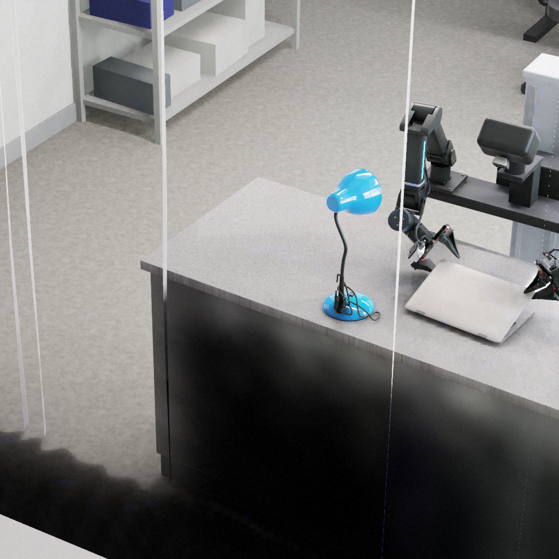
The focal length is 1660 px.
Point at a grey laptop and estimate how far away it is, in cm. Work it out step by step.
Location: (489, 304)
Edges: (420, 284), (526, 320)
Size in the image = √((526 − 420)² + (320 − 284)²) = 112 px
Physical size ≈ 31.2 cm
Distance from the camera = focal length × physical size ÷ size in the image = 1660 × 31.2 ÷ 112 = 462.4 cm
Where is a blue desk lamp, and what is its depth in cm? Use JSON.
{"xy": [360, 186], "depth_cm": 445.1}
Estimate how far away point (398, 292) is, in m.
4.72
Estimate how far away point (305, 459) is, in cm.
486.7
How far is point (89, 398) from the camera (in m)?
5.63
